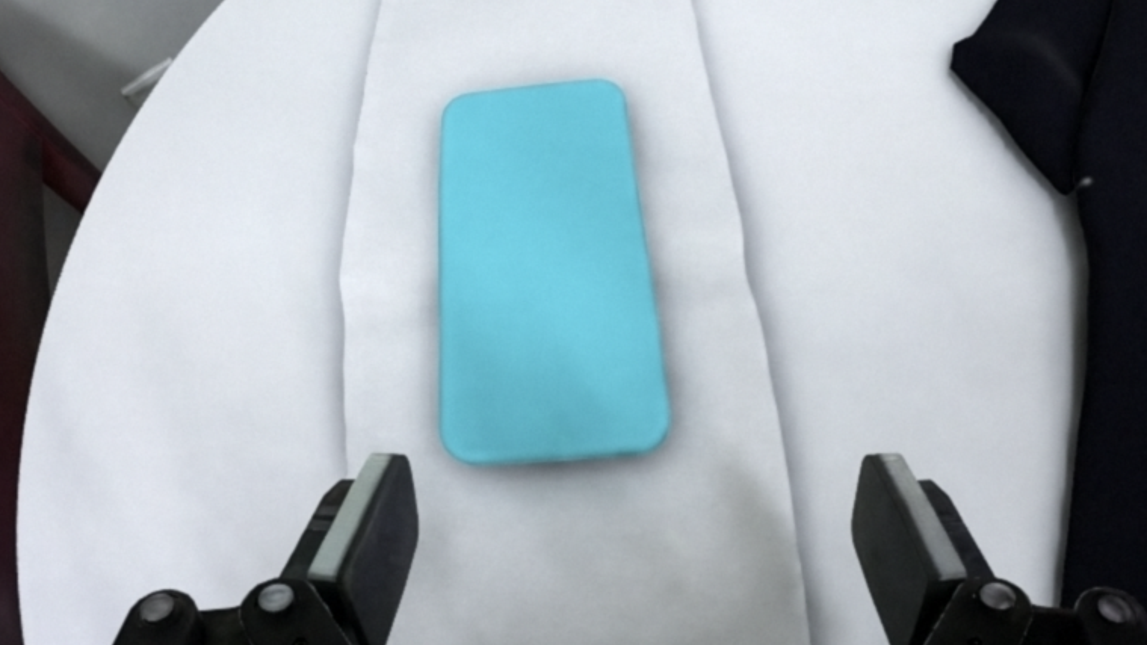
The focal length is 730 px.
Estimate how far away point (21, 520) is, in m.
0.214
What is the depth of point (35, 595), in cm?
20.1
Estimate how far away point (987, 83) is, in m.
0.273
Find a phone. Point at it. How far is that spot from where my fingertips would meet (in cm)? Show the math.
Where the fingertips would meet: pixel (636, 456), depth ≈ 14.6 cm
Phone: pixel (575, 331), depth ≈ 22.5 cm
Ahead = object depth - fingertip depth = 22.5 - 14.6 = 7.9 cm
Right of the fingertips ≈ -1.9 cm
Down from the fingertips ≈ -2.1 cm
Total distance = sqrt(ahead^2 + right^2 + down^2) = sqrt(7.9^2 + (-1.9)^2 + (-2.1)^2) = 8.4 cm
